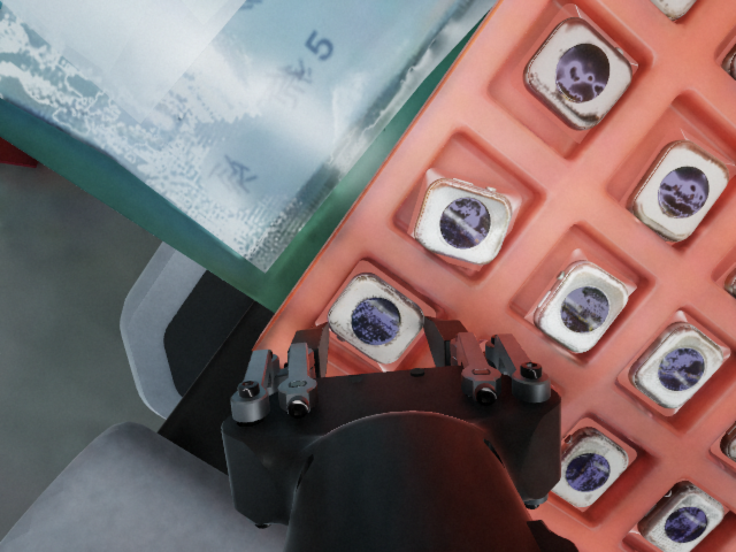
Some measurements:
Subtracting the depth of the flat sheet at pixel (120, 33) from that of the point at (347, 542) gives -15.0 centimetres.
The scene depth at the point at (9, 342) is 103.8 centimetres.
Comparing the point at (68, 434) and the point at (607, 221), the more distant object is the point at (68, 434).
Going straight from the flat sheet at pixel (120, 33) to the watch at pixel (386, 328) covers 19.4 centimetres.
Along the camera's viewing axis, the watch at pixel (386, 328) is 22.8 centimetres out.
